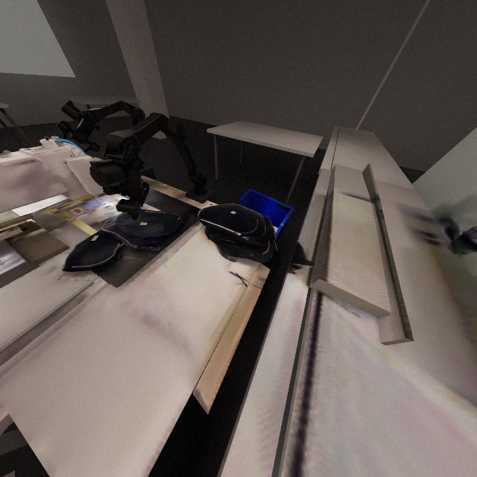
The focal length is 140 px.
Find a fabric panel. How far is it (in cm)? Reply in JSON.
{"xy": [154, 223], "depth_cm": 68.5}
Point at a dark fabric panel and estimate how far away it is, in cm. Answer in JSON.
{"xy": [86, 250], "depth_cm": 56.4}
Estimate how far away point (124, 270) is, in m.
0.539
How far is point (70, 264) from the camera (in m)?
0.520
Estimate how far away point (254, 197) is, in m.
1.393
